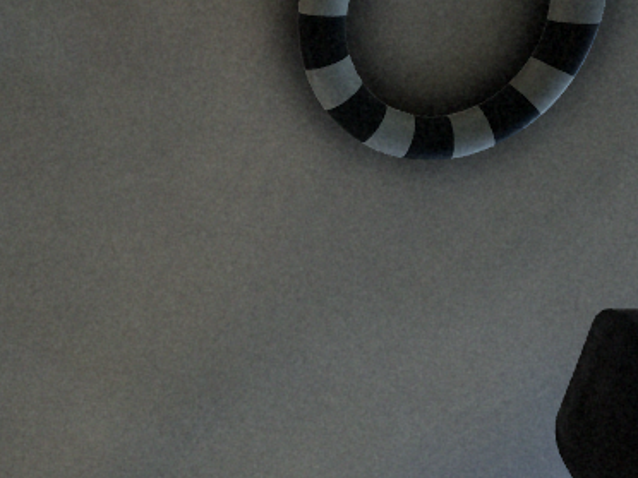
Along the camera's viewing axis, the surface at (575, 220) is 151 mm out.
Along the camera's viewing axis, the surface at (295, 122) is 130 mm out.
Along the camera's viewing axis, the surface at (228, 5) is 116 mm out.
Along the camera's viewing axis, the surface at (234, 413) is 175 mm out.
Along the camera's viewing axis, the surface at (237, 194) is 138 mm out.
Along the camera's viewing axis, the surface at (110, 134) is 127 mm out.
